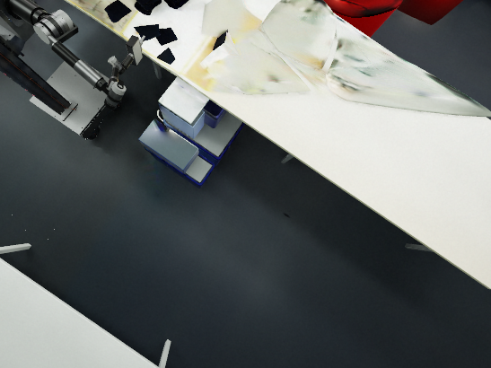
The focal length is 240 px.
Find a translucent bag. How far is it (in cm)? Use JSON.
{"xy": [308, 30], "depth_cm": 181.9}
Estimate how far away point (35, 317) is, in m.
1.429
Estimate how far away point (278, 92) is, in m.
1.734
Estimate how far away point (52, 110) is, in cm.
196.7
